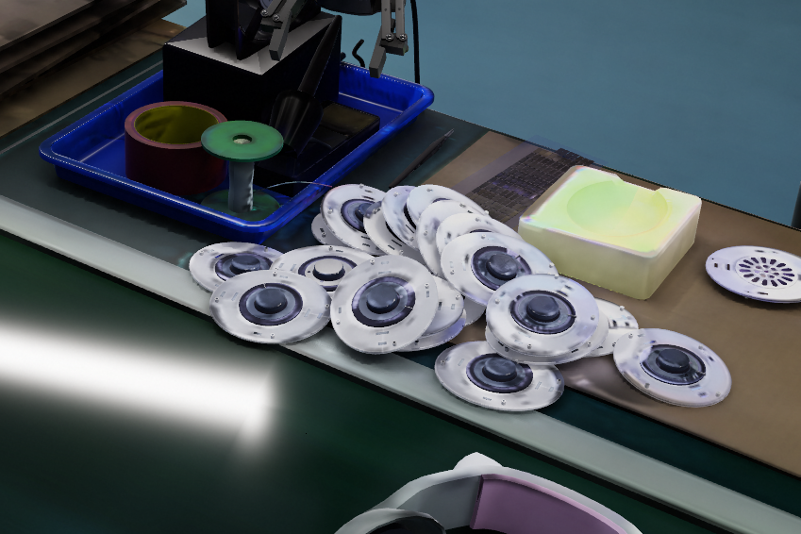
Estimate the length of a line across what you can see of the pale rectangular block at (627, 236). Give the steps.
Physical size ≈ 14.0 cm
Endpoints: (526, 209), (685, 252)
Size in pixels = √((685 − 526)² + (252 − 209)²) = 165 px
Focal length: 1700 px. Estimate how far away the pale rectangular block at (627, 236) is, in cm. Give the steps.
Depth = focal length × physical size / size in pixels = 1700 × 14.0 / 165 = 144.2 cm
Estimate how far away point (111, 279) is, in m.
1.383
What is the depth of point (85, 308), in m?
1.348
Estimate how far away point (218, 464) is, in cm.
119.1
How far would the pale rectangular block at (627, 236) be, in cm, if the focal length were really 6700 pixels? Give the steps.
Depth = focal length × physical size / size in pixels = 6700 × 14.0 / 165 = 568.5 cm
